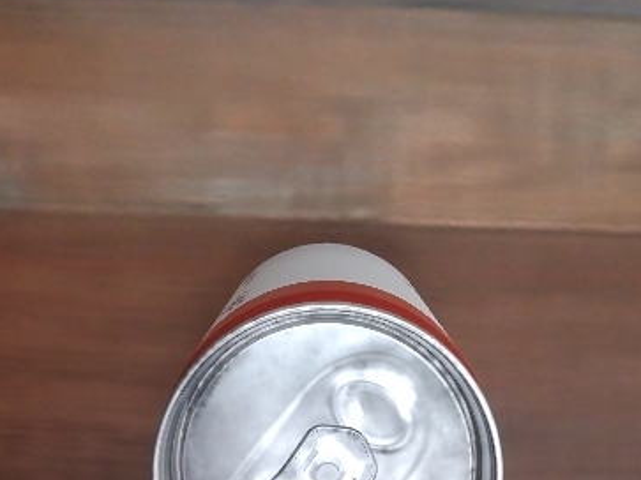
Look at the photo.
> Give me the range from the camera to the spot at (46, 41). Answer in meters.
0.202 meters.
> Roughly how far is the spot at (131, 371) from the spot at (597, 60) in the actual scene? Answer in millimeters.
142 millimeters.
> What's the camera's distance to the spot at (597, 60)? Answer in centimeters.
20.2 centimeters.
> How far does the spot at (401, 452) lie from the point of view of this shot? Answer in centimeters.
12.3 centimeters.
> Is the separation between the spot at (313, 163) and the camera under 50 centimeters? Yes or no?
Yes.
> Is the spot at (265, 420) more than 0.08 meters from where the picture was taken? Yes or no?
Yes.
